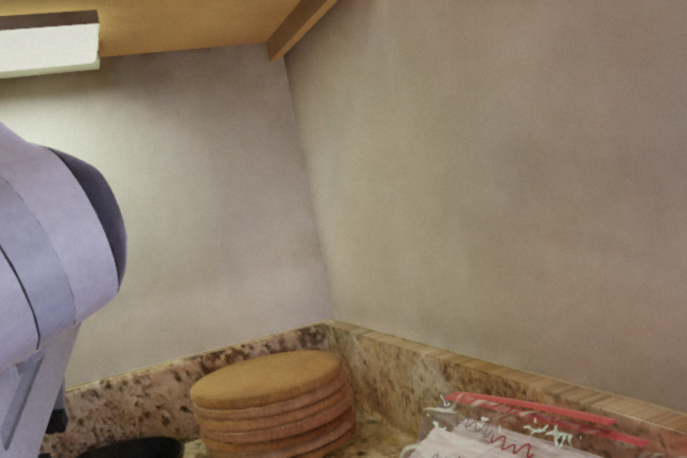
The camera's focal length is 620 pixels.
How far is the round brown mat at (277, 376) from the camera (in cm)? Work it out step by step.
Physical size ≈ 17.2 cm
Endpoints: (190, 396), (342, 363)
Size in pixels = √((342 − 190)² + (396 − 363)²) = 156 px
Distance = focal length × physical size ÷ size in pixels = 620 × 17.2 ÷ 156 = 68.4 cm
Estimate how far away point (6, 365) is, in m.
0.284
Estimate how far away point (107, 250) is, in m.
0.294
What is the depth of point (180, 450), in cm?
67.1
